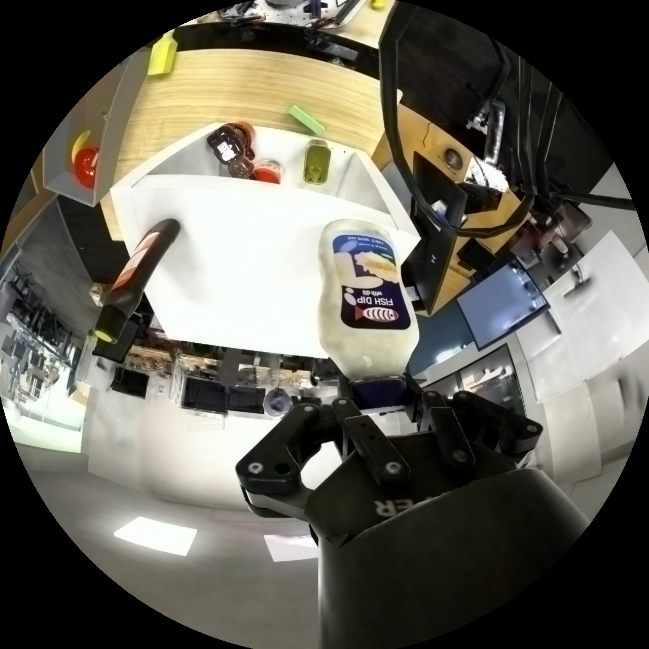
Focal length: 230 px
Where along the depth axis is the white sauce bottle at pixel [356, 297], counting from the camera?
Maybe 16.0cm.
Work out how far the surface at [284, 239] is from the dark brown bottle at pixel [235, 156].
~27.0cm
what is distance of the dark brown bottle at pixel [235, 156] to the camera
Looks like 34.3cm.
What is the range offset of the meat can at pixel [313, 158] behind the surface at [124, 275]?
Approximately 24.6cm.
i need the depth for the surface at [300, 329]
About 45.4cm.
